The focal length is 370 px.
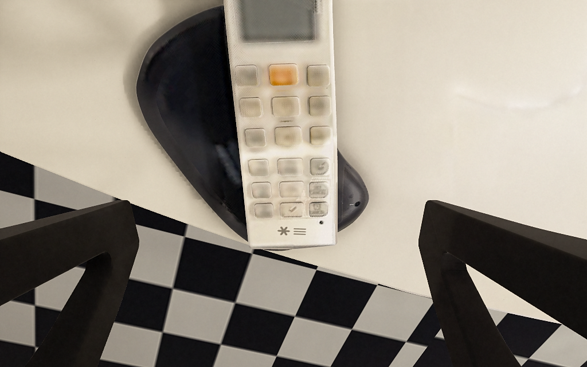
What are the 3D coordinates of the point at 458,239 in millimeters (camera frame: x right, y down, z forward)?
(34, 12, 76)

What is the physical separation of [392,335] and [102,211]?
144.9 cm

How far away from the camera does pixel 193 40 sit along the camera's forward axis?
163 millimetres

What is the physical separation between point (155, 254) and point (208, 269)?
6.77 inches

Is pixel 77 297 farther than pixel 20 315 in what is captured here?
No

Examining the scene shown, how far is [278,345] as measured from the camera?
4.521 ft

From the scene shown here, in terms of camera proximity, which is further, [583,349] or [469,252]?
[583,349]

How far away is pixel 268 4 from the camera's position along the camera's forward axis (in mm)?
138

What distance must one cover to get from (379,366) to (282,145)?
150.9 centimetres

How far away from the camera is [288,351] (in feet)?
4.571

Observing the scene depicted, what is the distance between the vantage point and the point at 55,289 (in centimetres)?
124.1

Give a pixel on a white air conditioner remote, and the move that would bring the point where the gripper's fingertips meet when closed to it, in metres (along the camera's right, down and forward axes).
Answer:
(280, 200), offset (-0.003, -0.002, 0.080)

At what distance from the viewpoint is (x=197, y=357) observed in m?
1.408

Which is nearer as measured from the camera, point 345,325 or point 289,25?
point 289,25

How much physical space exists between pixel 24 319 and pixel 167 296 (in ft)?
1.756

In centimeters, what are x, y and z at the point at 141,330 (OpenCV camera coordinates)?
(-55.0, 53.4, 133.6)

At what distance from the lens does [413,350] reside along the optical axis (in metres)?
1.394

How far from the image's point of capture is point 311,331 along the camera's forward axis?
1.342 m
